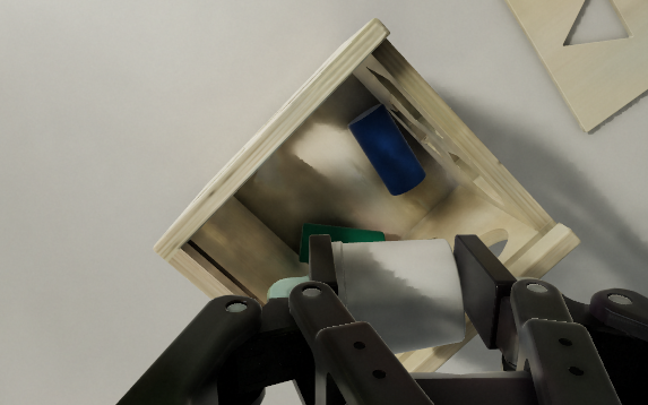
Q1. how far away is the wooden sorter lid board near 621,65 from the blue cylinder near 387,148
[millimeters] Return JSON.
A1. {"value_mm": 181}

Q2. Which one's further back, the surface at 368,385 or the blue cylinder near 387,148? Return JSON.
A2. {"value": "blue cylinder near 387,148"}

Q3. For this image, determine the depth of the surface at 329,294. [millimeters] Return JSON.
A3. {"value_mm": 120}

Q4. Which is closest to the camera between the surface at 45,359 and the surface at 52,6? Return JSON.
A4. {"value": "surface at 52,6"}

Q5. Quick one: depth of the wooden sorter lid board near 621,65? [millimeters] Return JSON.
A5. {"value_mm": 345}

Q6. How far away does the surface at 59,390 sit from the point where this was shot? [millimeters] Return JSON.
A6. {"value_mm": 384}

